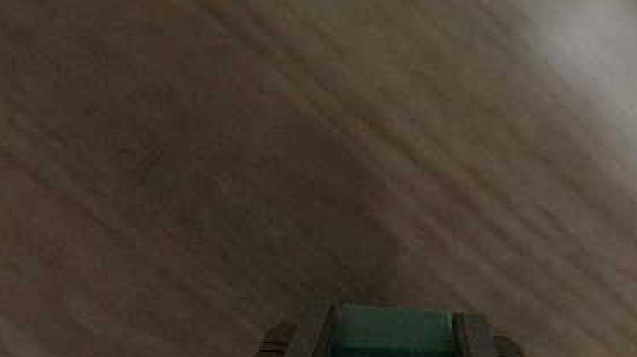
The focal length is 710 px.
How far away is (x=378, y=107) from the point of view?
0.18 metres

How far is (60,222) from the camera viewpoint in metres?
0.20

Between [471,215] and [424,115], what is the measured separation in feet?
0.10

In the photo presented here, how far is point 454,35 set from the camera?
0.581ft

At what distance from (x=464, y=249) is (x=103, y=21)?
0.11 metres

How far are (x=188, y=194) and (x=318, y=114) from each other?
0.136 ft

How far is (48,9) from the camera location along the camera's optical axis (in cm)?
19.0

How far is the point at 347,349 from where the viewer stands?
0.477 feet

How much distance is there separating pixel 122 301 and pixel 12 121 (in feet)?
0.18

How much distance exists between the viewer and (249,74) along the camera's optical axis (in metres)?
0.19

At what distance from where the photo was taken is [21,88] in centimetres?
19.4

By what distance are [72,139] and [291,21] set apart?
0.217 feet

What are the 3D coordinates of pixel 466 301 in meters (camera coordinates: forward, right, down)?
(0.189, 0.041, 0.034)

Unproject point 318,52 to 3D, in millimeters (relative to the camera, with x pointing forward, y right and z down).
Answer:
(182, 1, -32)

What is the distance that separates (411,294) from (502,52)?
0.226ft

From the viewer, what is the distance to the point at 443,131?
18.2cm

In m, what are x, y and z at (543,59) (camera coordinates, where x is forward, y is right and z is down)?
(0.175, 0.057, -0.030)

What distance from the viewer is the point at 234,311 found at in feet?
0.65
